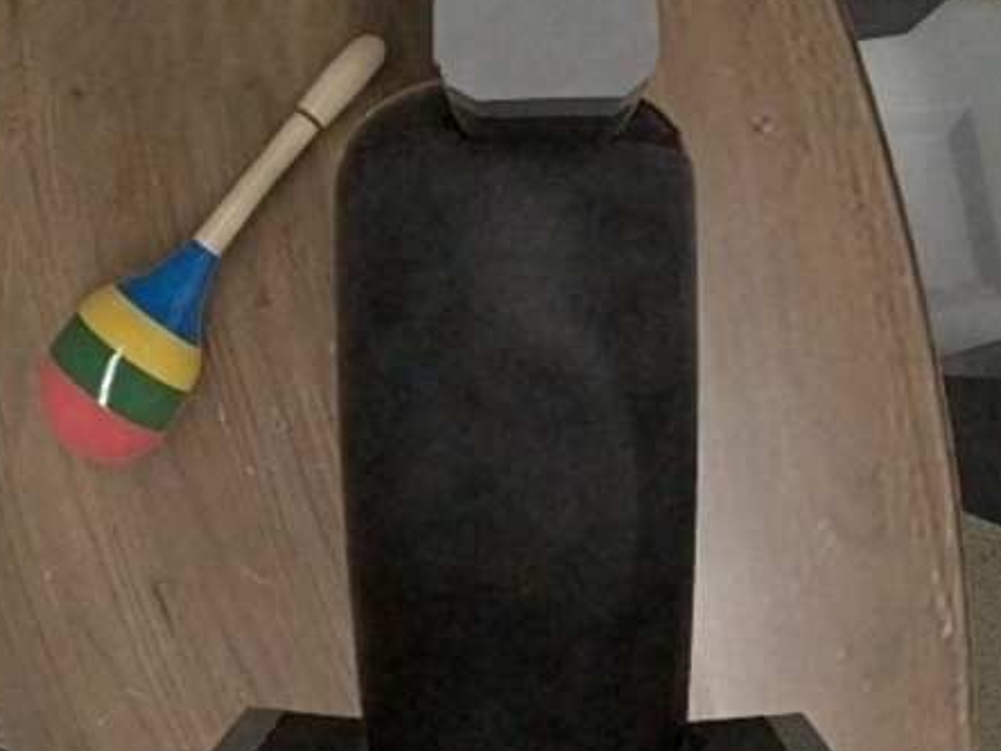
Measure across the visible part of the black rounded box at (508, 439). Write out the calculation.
True size ≈ 3.8 cm
Endpoints: (338, 439), (698, 439)
Size in the image = 698 − 338 = 360 px
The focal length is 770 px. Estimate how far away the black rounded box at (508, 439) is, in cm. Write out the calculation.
Distance = focal length × true size ÷ size in the image = 770 × 3.8 ÷ 360 = 8.1 cm
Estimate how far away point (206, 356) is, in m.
0.285
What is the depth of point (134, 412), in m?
0.240
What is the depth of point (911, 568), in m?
0.296
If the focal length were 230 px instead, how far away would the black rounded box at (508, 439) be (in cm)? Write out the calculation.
Distance = focal length × true size ÷ size in the image = 230 × 3.8 ÷ 360 = 2.4 cm
